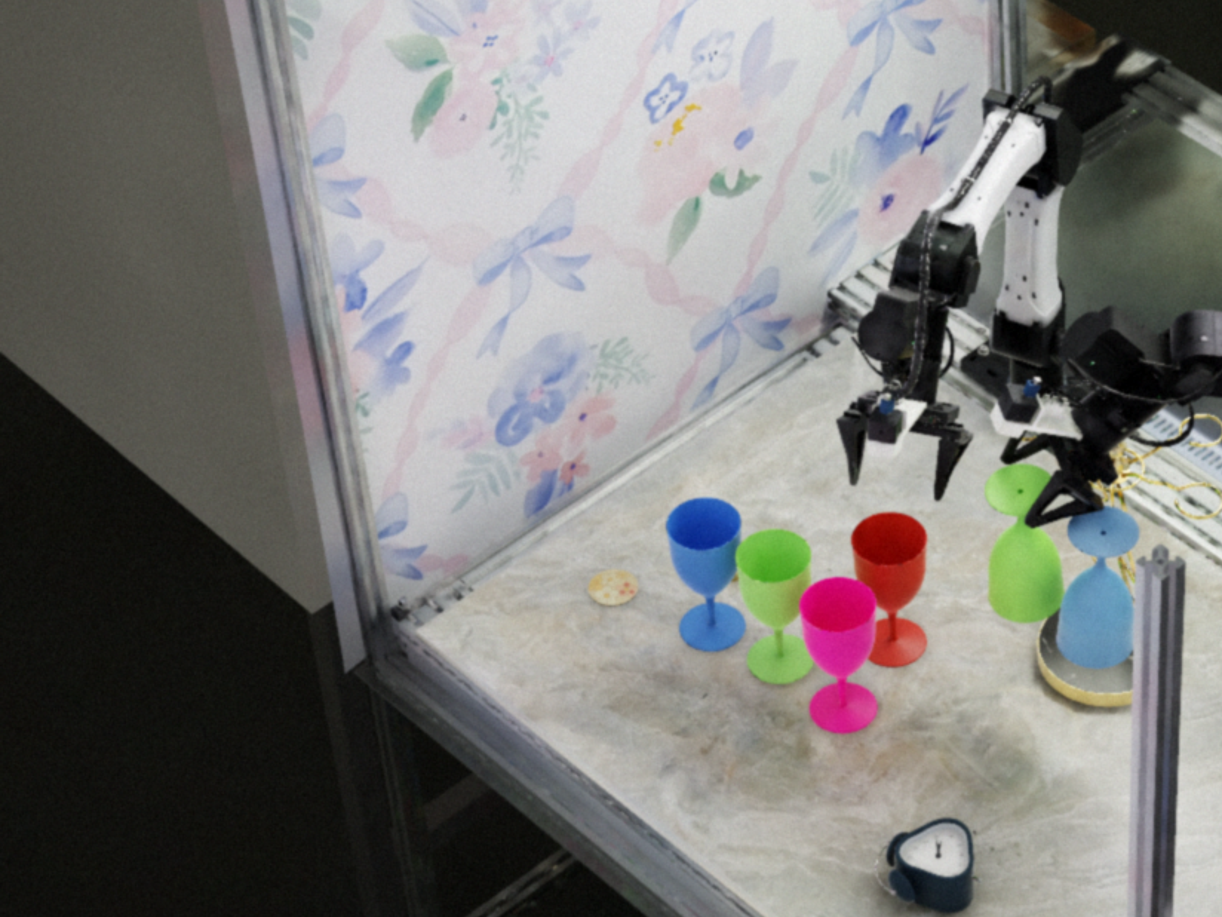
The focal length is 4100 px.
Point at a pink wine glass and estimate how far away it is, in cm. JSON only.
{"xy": [844, 647], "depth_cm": 438.7}
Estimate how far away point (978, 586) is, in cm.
463.4
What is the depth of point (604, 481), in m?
4.84
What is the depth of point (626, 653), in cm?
458.9
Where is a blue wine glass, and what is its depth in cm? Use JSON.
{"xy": [1105, 618], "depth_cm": 430.0}
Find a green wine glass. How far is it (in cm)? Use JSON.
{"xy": [1035, 582], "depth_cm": 435.7}
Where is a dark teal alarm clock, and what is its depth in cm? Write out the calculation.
Pixel: (943, 845)
Edge pixels: (884, 847), (974, 873)
Span in the image = sqrt((974 - 884)^2 + (873 - 847)^2) = 94 px
Real span ≈ 10.3 cm
Distance = focal length * real span / span in the image = 4100 * 10.3 / 94 = 449.3 cm
